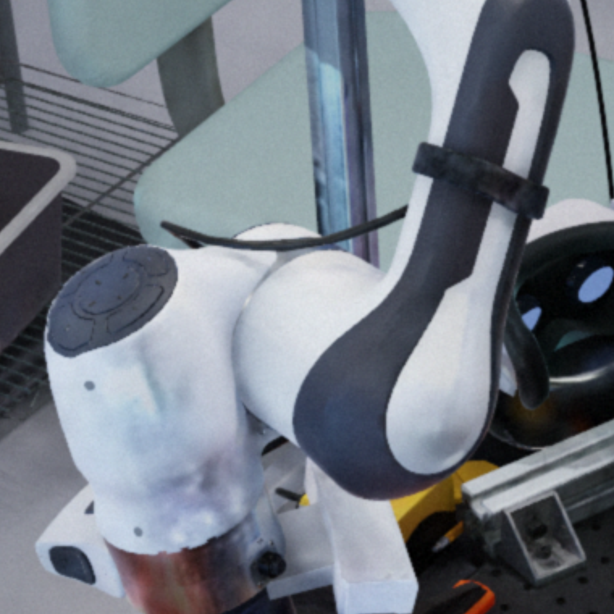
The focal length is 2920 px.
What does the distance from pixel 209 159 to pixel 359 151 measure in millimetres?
1024

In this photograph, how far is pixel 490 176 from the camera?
1.371 meters

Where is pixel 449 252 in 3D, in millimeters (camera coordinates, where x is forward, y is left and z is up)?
(1371, -67, 25)

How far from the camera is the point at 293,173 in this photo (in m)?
2.875

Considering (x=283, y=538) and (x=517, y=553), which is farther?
(x=517, y=553)

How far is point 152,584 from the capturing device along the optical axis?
57.34 inches

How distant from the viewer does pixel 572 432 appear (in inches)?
79.19

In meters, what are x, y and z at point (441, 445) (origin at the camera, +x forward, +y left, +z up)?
(1.384, -0.064, -0.066)

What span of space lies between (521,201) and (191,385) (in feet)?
0.593

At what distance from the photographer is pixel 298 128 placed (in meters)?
2.949

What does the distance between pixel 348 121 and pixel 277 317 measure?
474 mm

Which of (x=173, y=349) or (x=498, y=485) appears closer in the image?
(x=173, y=349)

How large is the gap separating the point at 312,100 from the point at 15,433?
5.034ft

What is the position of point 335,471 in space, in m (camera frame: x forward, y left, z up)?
(1.389, -0.013, -0.078)

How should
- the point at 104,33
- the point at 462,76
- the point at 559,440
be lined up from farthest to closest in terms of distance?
the point at 104,33 > the point at 559,440 > the point at 462,76

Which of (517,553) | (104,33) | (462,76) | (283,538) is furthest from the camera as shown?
(104,33)

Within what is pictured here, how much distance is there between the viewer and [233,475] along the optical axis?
56.75 inches

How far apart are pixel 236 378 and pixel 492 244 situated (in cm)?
15.0

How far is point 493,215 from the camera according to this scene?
1.383 meters

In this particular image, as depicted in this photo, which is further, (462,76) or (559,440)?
(559,440)

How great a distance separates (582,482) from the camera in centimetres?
191.0

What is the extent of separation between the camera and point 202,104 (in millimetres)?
3050

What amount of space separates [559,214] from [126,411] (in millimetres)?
702
